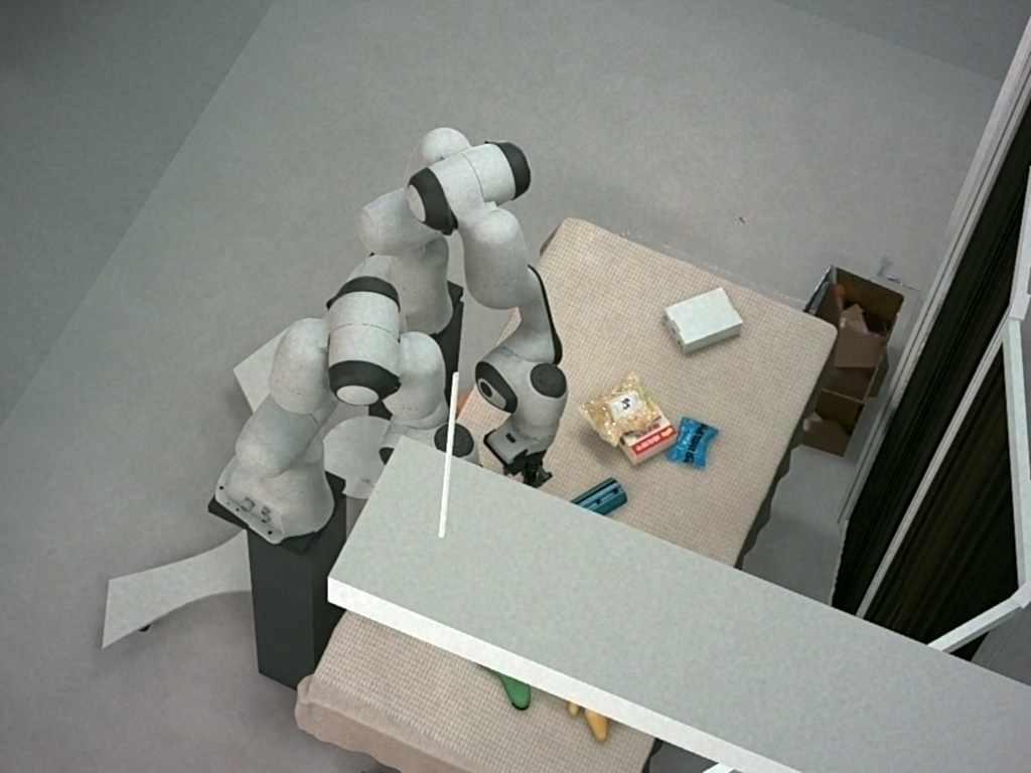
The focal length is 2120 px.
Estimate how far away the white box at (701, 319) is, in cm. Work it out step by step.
True size ≈ 13.9 cm
Endpoints: (669, 332), (733, 308)
Size in the image = √((733 - 669)² + (332 - 308)²) = 68 px
Distance = focal length · true size / size in the image = 2120 · 13.9 / 68 = 433.4 cm
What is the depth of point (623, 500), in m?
4.064
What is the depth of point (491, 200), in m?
3.625
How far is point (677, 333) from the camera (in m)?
4.249
